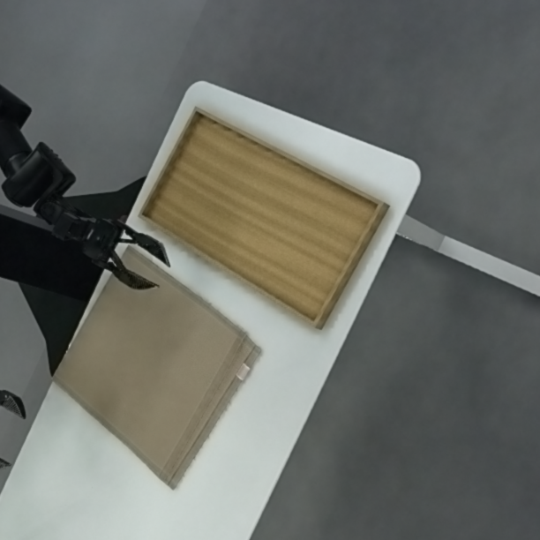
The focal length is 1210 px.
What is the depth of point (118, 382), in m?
2.484
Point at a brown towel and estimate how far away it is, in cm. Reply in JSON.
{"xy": [121, 352], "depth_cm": 249.8}
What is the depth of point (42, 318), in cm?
329.0
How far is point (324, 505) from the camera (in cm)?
299.9
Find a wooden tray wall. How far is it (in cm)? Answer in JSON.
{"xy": [193, 248], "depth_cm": 241.9}
